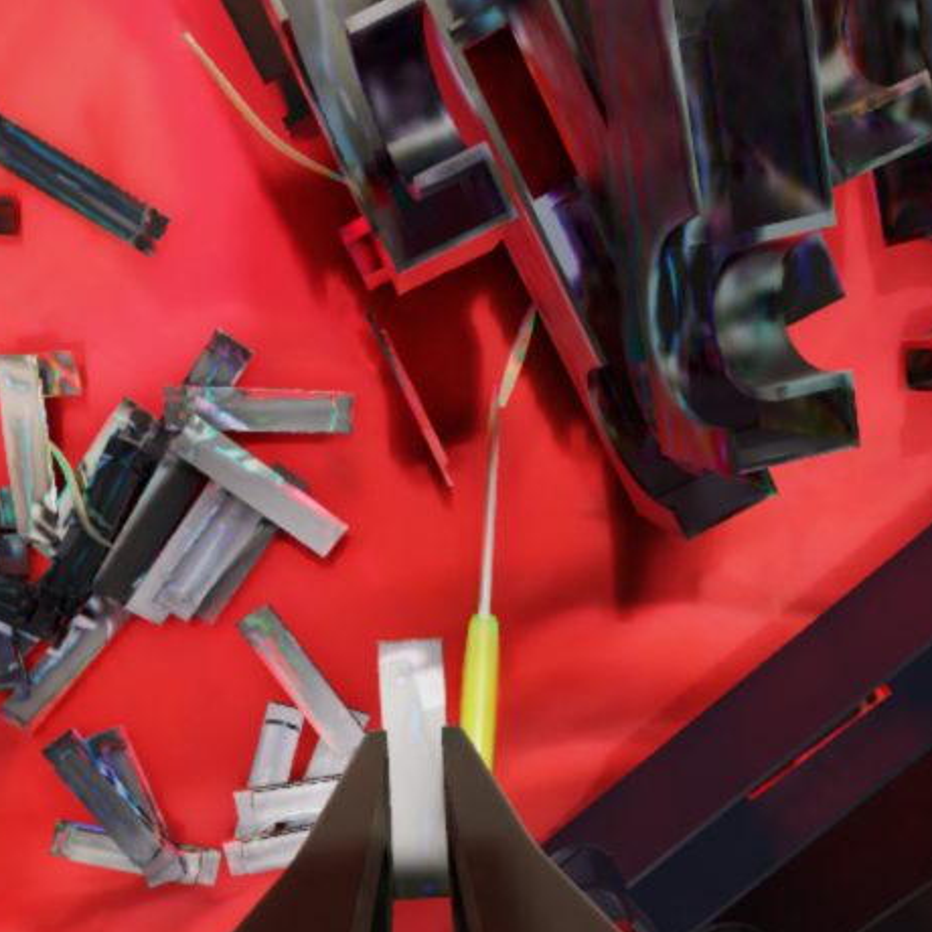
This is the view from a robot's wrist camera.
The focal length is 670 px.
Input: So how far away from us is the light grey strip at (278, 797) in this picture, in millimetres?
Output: About 172 mm.
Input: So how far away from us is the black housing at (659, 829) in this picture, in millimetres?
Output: About 157 mm.
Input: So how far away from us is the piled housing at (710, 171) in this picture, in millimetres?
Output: About 126 mm.
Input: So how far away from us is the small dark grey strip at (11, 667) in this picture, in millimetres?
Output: About 163 mm.
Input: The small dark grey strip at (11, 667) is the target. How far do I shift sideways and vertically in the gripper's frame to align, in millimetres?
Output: Shift 97 mm left and 24 mm down.
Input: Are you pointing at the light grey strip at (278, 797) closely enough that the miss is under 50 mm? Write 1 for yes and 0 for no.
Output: 0
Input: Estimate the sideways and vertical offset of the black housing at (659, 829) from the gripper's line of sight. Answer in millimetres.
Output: Go 58 mm right and 55 mm down.
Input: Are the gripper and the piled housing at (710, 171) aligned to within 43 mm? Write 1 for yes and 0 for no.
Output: 0
